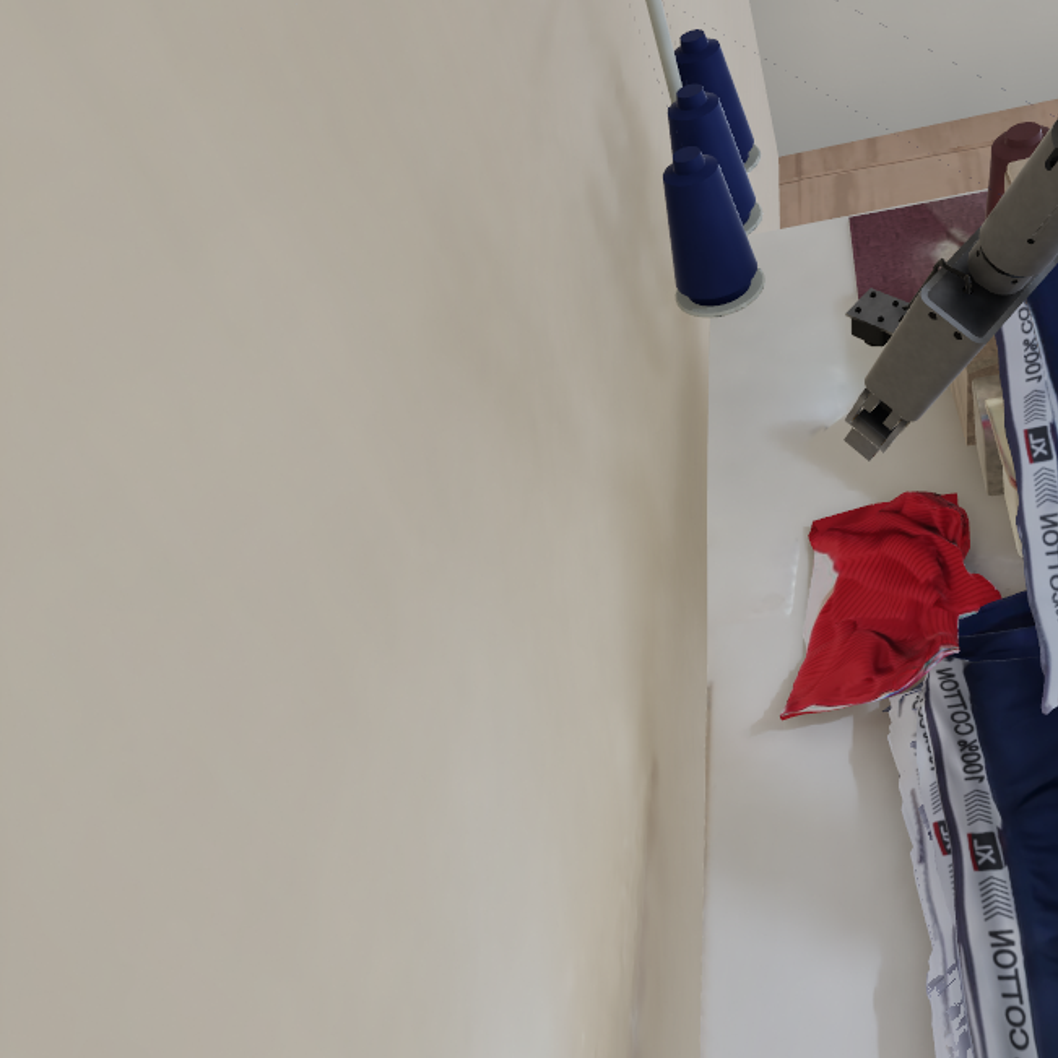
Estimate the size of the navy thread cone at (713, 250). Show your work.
Actual size: about 13.6 cm
Edges: (701, 153), (720, 305)
Size in the image = sqrt((720 - 701)^2 + (305 - 153)^2) = 153 px
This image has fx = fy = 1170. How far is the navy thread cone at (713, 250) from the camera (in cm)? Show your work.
Distance from the camera = focal length * actual size / size in the image = 1170 * 13.6 / 153 = 104.0 cm
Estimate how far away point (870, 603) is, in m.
0.930
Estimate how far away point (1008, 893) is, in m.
0.726
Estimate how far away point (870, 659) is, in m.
0.887
